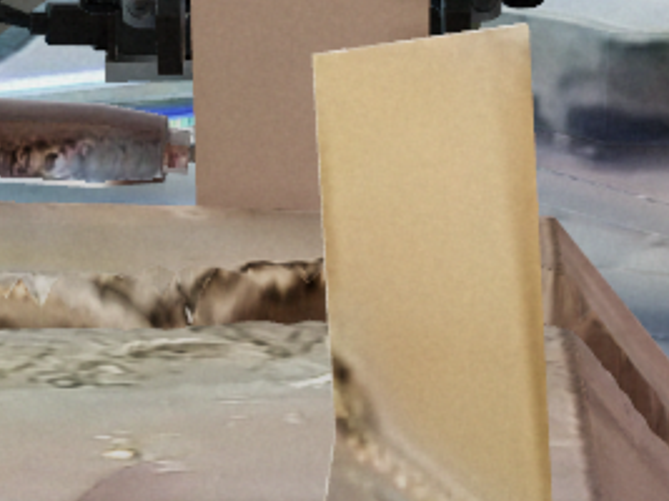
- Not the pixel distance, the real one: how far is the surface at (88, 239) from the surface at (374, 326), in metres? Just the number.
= 0.30
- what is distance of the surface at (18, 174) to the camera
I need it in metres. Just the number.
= 1.97
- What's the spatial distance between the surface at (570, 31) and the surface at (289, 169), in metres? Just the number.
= 0.68
